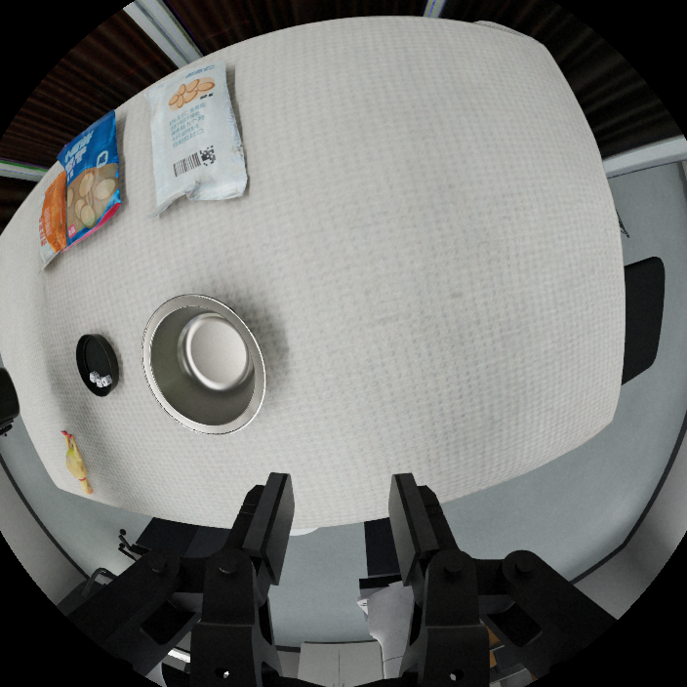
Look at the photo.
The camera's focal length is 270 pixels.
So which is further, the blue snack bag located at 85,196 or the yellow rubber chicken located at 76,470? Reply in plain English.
Looks like the yellow rubber chicken.
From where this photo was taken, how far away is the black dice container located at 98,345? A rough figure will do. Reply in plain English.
25 cm.
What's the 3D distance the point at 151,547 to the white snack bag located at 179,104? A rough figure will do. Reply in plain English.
About 75 cm apart.
